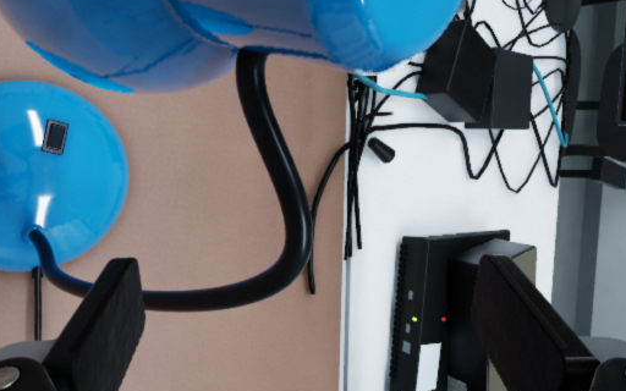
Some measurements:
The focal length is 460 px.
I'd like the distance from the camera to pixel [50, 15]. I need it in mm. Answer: Approx. 135 mm.
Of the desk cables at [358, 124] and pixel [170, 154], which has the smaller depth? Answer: Pixel [170, 154].
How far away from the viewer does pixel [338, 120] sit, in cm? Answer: Approx. 58.0 cm.
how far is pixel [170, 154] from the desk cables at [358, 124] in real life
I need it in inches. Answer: Approx. 10.2 in.
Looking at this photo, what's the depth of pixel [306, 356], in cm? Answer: Approx. 58.5 cm.
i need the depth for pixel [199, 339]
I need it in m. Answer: Approx. 0.477 m.
